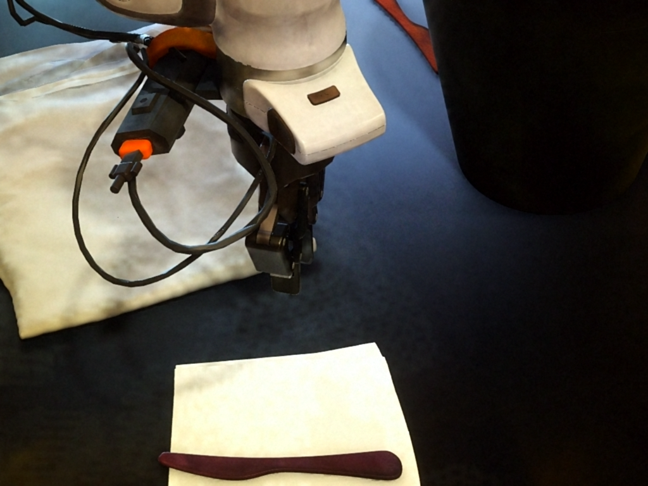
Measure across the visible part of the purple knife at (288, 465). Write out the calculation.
Actual size: about 17.1 cm
Opposite edges: (165, 466), (402, 465)
Size in the image = sqrt((402 - 165)^2 + (466 - 465)^2) = 237 px
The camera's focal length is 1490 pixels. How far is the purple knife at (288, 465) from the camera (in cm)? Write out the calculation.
Depth = focal length * actual size / size in the image = 1490 * 17.1 / 237 = 107.5 cm
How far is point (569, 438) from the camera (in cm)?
110.0
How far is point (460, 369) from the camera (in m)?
1.15
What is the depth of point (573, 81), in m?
1.14
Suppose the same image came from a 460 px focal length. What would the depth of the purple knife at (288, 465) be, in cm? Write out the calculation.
Depth = focal length * actual size / size in the image = 460 * 17.1 / 237 = 33.2 cm
